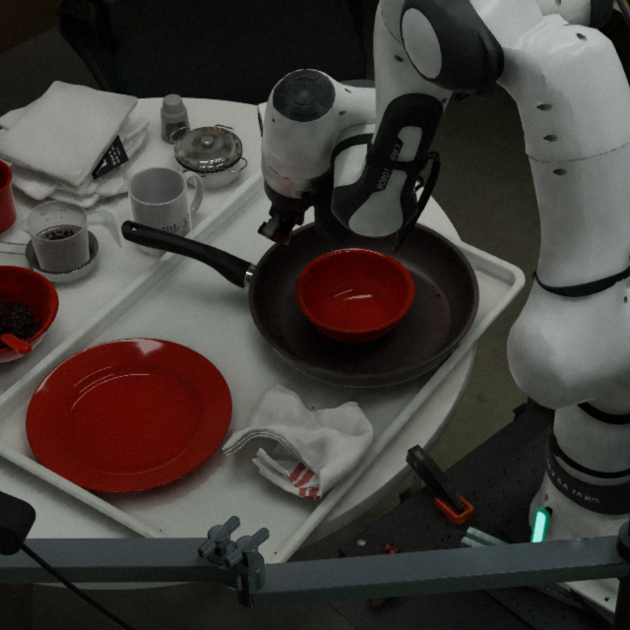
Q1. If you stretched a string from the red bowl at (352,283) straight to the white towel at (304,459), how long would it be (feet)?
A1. Approx. 1.1ft

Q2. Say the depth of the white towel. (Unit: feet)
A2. Approx. 6.4ft

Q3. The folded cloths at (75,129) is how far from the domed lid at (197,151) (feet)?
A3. Approx. 0.6ft

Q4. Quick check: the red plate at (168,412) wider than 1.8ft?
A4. Nope

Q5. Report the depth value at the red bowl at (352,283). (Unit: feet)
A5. Approx. 7.2ft

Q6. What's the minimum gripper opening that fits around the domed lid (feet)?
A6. Approx. 0.3ft

